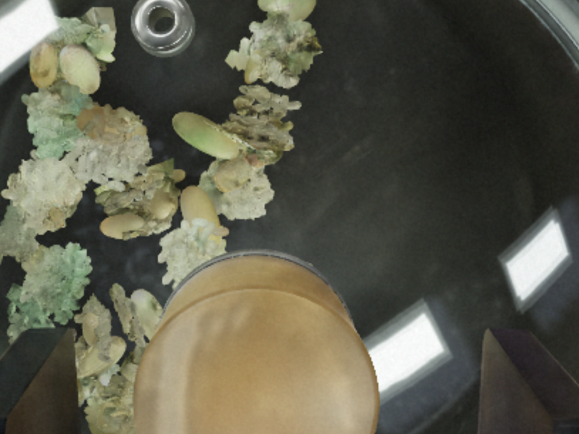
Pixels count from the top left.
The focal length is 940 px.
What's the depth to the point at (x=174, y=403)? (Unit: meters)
0.134

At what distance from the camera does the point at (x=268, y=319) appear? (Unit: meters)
0.132

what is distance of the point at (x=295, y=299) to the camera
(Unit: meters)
0.132

